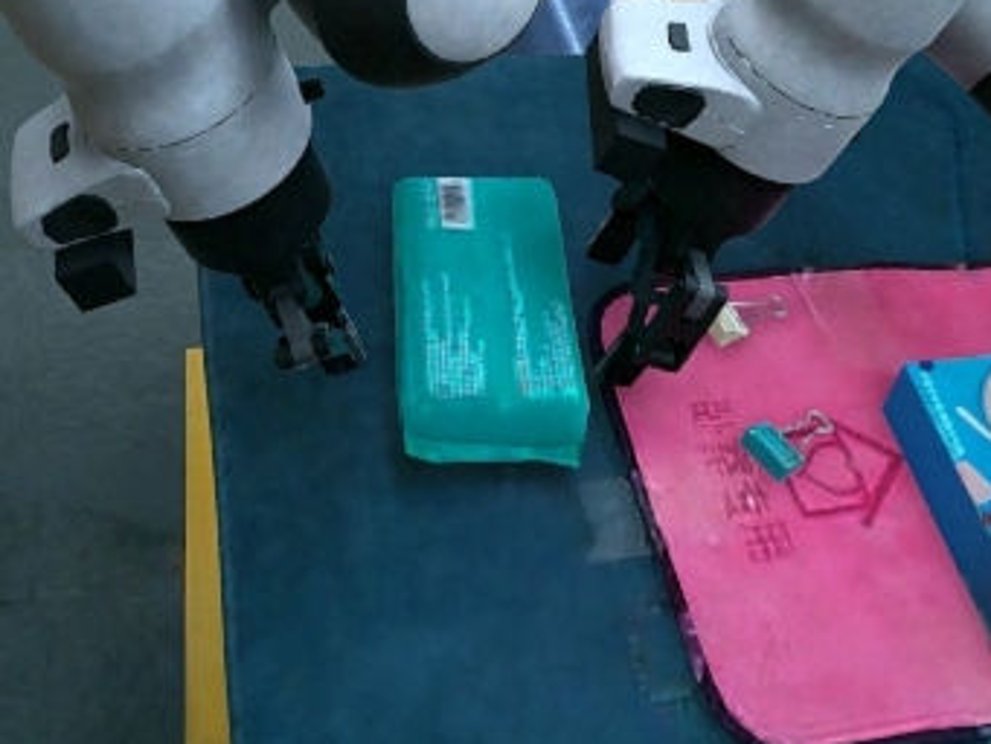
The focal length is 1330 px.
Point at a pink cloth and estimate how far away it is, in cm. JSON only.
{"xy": [893, 643], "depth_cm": 65.5}
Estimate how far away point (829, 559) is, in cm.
68.4
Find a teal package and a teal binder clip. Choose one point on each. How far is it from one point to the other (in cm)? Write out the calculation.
Teal package: pixel (507, 326), depth ~ 70.8 cm
Teal binder clip: pixel (754, 437), depth ~ 71.7 cm
Difference in the image plane ~ 14.6 cm
Depth difference = 71.7 - 70.8 = 0.9 cm
Straight-line distance = sqrt(difference in the image plane**2 + depth difference**2) = sqrt(14.6**2 + 0.9**2) = 14.6 cm
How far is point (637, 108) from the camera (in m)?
0.613
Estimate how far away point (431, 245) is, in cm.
74.3
